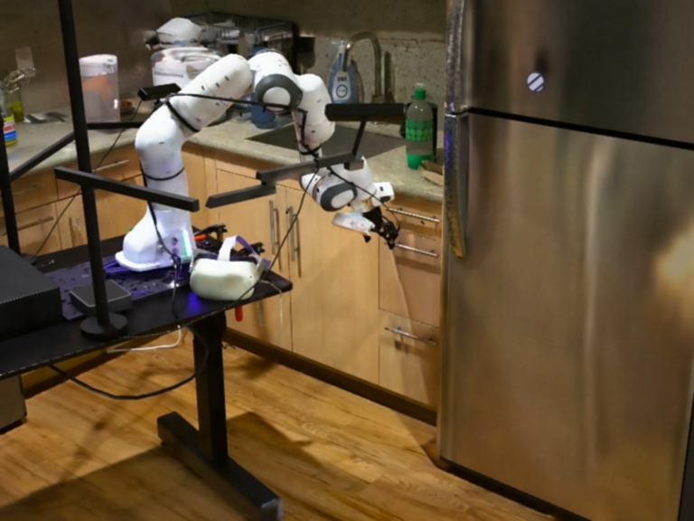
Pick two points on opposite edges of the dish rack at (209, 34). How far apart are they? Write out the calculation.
Real size ~ 54.6 cm
Edges: (160, 27), (299, 46)
Size in the image = sqrt((299 - 160)**2 + (46 - 27)**2) = 140 px
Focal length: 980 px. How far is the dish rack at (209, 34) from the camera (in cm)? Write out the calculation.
Distance from the camera = focal length * real size / size in the image = 980 * 54.6 / 140 = 382.2 cm
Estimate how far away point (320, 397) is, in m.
3.529
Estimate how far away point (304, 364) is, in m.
3.756
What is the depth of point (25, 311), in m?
2.353
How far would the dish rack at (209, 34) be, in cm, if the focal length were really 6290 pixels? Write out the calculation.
Distance from the camera = focal length * real size / size in the image = 6290 * 54.6 / 140 = 2453.1 cm
